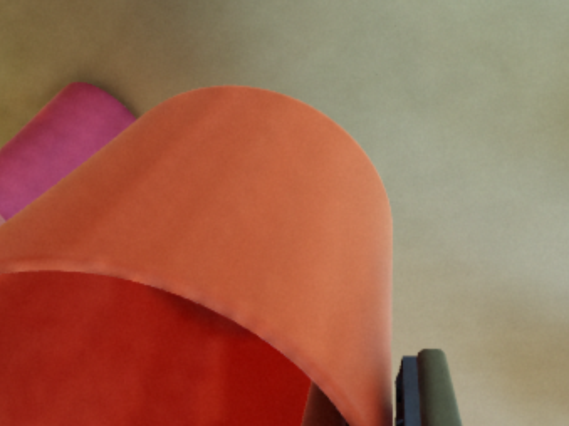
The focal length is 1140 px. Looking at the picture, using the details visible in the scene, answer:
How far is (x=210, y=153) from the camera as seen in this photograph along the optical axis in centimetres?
17.1

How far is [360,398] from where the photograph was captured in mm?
140

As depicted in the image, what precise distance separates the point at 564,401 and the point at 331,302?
1.175 ft

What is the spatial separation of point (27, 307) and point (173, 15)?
1.062ft

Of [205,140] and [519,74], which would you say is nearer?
[205,140]

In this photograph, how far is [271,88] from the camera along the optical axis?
0.487m

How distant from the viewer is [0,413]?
0.188m

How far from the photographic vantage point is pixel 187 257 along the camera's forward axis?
13.8 cm

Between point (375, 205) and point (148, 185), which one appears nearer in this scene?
point (148, 185)

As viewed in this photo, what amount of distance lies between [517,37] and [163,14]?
0.186m

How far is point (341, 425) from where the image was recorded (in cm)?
14.2

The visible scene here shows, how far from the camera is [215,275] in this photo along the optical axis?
0.447ft

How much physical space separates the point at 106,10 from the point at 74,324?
13.76 inches

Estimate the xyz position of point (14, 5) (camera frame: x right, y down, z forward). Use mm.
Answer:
(-136, -104, 588)

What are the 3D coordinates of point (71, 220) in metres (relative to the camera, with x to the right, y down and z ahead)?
(-0.027, 0.001, 0.146)

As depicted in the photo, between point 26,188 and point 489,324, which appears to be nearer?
point 489,324

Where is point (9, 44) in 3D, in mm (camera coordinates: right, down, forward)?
(-145, -89, 617)

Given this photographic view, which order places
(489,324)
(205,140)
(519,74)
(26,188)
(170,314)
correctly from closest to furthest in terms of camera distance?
(205,140) → (170,314) → (519,74) → (489,324) → (26,188)

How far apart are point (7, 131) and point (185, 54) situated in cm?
20.7

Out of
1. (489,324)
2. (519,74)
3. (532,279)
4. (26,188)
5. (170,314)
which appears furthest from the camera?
(26,188)

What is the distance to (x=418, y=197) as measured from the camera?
1.524 ft

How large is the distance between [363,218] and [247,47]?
308 millimetres

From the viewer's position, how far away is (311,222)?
0.538 feet
